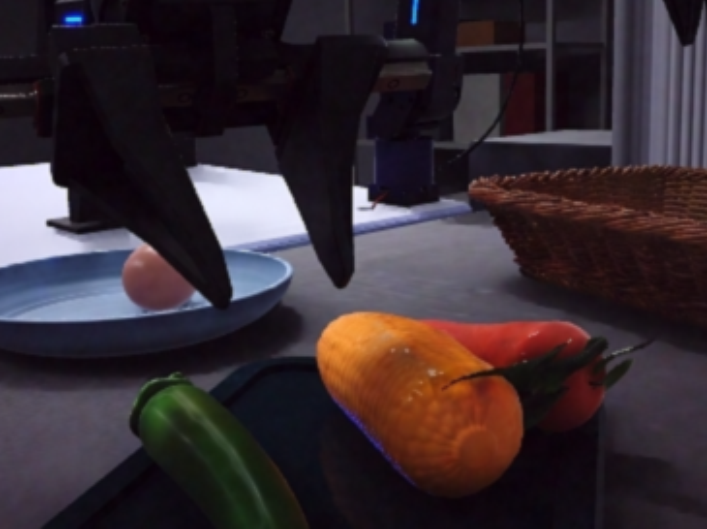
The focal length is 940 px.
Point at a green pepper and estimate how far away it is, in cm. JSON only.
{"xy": [196, 435], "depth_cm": 29.2}
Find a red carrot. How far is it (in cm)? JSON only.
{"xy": [572, 371], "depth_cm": 32.0}
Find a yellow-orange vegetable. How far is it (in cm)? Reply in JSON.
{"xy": [382, 382], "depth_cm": 30.6}
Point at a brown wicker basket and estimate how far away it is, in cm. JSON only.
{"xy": [673, 254], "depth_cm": 48.5}
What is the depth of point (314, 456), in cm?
33.8
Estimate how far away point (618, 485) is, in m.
0.319
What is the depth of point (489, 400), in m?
0.287
